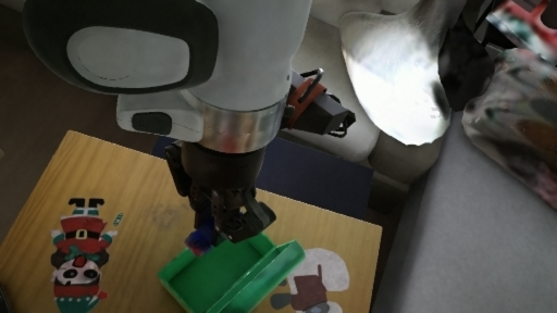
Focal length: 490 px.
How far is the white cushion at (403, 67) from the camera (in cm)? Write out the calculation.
Actual size ≈ 37.1 cm
Opposite edges: (403, 13), (403, 143)
Apparent size = 143 - 13 = 130 px
Depth = focal length × actual size / apparent size = 490 × 37.1 / 130 = 139.8 cm
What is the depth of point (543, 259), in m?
1.364
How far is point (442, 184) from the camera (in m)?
1.442
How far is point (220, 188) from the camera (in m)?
0.424
